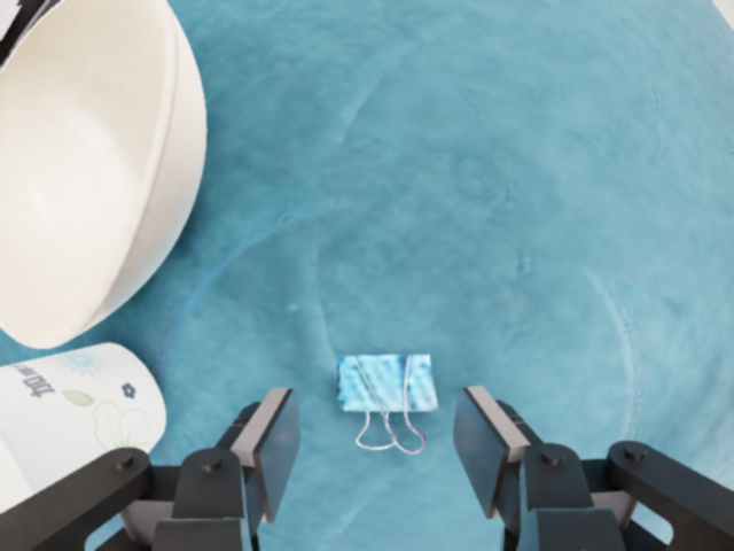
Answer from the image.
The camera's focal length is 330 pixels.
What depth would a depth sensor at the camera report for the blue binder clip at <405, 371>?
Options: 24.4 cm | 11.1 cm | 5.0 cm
11.1 cm
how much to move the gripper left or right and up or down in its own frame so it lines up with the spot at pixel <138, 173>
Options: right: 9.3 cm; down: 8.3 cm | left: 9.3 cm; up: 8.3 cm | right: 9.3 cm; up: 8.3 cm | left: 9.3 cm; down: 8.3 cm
left: 9.3 cm; up: 8.3 cm
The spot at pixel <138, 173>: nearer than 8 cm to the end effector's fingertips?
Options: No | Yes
No
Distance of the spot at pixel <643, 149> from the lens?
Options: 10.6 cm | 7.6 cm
10.6 cm
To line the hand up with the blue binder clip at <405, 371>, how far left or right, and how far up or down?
right: 1.0 cm; up: 1.0 cm
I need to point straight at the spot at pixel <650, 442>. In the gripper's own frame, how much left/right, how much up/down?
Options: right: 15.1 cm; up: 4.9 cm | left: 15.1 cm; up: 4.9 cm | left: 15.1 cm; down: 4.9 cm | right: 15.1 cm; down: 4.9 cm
right: 15.1 cm; down: 4.9 cm
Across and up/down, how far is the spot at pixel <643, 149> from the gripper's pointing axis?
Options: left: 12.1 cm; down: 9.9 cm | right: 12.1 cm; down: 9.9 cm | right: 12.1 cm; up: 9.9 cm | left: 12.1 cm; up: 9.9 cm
right: 12.1 cm; up: 9.9 cm
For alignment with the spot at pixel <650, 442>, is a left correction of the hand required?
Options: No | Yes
No
